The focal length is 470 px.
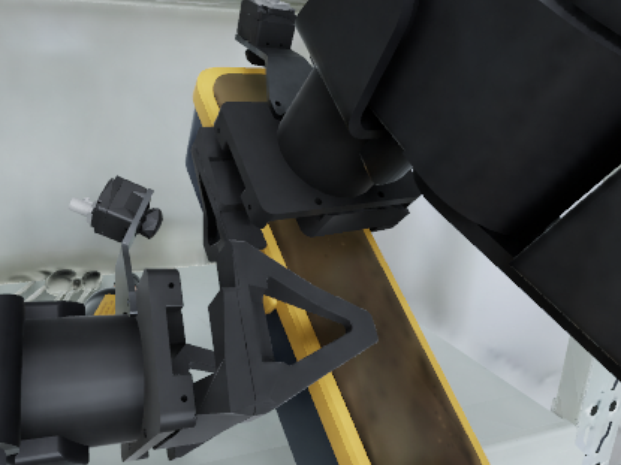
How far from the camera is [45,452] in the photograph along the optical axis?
0.165 m

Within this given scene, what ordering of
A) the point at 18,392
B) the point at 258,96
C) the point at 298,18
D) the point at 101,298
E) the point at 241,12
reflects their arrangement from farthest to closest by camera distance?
the point at 101,298, the point at 258,96, the point at 241,12, the point at 298,18, the point at 18,392

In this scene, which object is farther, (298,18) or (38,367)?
(298,18)

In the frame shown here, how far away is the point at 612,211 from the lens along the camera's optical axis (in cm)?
13.1

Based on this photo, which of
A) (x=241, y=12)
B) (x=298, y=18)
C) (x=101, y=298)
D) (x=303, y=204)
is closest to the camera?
(x=298, y=18)

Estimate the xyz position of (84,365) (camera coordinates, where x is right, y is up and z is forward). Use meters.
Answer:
(-0.089, -0.052, 0.175)

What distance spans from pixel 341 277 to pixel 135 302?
10.5 centimetres

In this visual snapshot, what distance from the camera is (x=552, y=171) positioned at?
0.143 m

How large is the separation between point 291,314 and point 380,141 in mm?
90

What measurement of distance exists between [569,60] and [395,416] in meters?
0.160

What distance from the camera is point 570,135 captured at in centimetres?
13.6

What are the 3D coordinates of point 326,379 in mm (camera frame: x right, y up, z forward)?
(7, -67, 216)

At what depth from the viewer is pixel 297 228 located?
0.834ft

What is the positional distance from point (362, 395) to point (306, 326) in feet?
0.133

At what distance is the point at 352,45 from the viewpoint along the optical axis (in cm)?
17.2

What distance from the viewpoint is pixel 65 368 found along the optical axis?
17.1 cm

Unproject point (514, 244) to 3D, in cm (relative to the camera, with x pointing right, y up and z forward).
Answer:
(6.6, -0.4, 16.4)

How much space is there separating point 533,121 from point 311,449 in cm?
18.0

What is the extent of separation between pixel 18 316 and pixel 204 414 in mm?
82

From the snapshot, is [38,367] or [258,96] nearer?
[38,367]

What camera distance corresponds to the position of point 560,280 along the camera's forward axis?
5.70 inches

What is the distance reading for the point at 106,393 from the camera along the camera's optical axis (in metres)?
0.176
